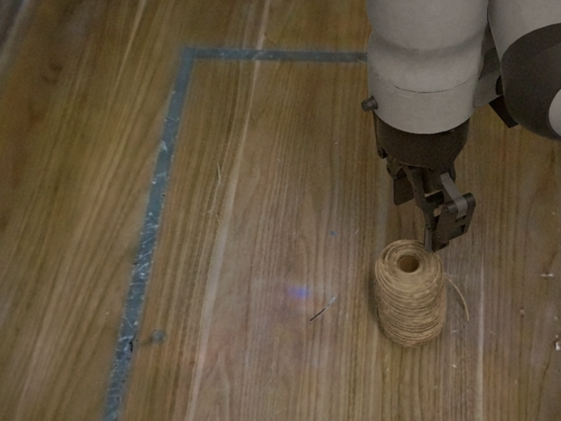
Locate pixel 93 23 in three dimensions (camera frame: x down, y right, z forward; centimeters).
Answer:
(-25.0, -25.0, 136.0)

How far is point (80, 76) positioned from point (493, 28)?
2.357ft

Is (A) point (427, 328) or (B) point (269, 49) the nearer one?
(A) point (427, 328)

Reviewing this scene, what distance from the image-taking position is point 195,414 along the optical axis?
3.293ft

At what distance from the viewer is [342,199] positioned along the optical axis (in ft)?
3.783

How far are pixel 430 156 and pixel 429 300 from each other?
0.688 ft

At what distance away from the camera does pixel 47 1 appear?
1.393 metres

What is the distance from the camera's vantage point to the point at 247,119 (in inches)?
48.69

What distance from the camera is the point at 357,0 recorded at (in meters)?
1.353

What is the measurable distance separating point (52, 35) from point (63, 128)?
0.170 m

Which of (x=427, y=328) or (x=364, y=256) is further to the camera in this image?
(x=364, y=256)

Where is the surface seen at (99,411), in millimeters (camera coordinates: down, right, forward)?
(200, -179, 1013)

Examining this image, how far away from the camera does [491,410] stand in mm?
986

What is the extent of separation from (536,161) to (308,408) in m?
0.402

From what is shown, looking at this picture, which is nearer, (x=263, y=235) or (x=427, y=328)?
(x=427, y=328)

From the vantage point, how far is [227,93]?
1266mm

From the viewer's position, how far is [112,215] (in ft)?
3.808

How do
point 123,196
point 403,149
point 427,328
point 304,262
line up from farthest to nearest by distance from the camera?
point 123,196, point 304,262, point 427,328, point 403,149

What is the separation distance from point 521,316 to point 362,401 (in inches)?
7.49

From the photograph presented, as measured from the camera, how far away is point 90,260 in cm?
112.5

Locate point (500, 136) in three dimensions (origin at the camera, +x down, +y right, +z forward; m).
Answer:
(-0.087, 0.257, 1.194)

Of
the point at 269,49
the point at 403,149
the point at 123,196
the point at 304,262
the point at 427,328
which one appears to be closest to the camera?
the point at 403,149

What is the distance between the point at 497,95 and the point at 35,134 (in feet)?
2.124
